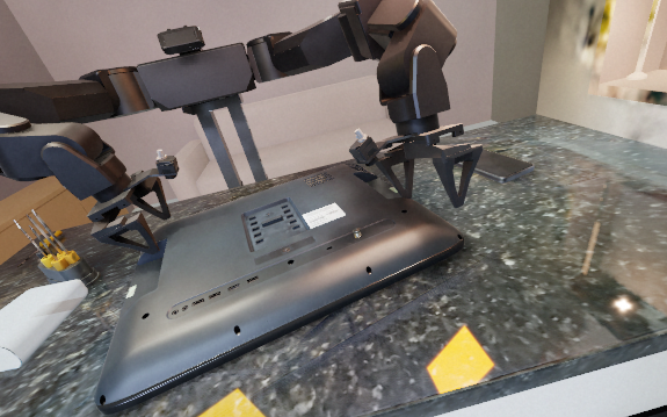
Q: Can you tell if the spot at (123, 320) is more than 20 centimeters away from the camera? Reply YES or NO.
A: YES
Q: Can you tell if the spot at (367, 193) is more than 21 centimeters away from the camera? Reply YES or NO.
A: YES
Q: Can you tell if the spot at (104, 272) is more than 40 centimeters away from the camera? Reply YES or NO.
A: YES
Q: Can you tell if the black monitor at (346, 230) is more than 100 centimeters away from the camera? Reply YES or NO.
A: NO
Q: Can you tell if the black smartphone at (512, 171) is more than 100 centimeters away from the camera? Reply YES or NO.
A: NO
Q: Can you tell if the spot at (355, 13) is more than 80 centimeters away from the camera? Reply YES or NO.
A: NO
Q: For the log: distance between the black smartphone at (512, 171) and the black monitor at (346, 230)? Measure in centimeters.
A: 33.6 centimeters
